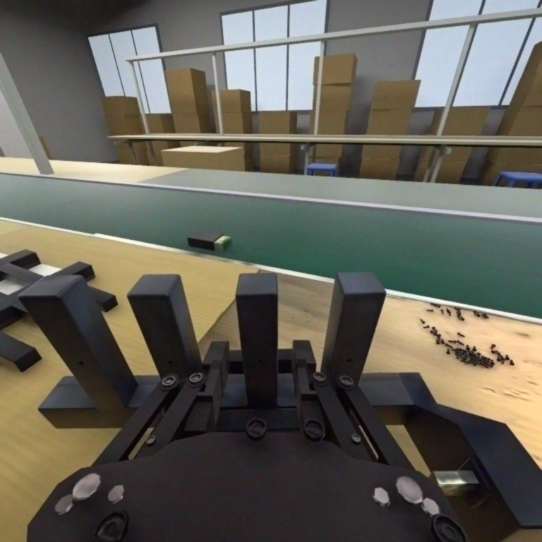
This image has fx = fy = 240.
**Question:** How far does the surface at <328, 230> lie from the point of view of this shot?
**Answer:** 49.3 centimeters

**Question:** how far away is the surface at <145, 422> from the surface at <328, 230>
**Answer:** 46.2 centimeters

**Question:** what depth is the surface at <282, 393> at
**Answer:** 13.8 centimeters

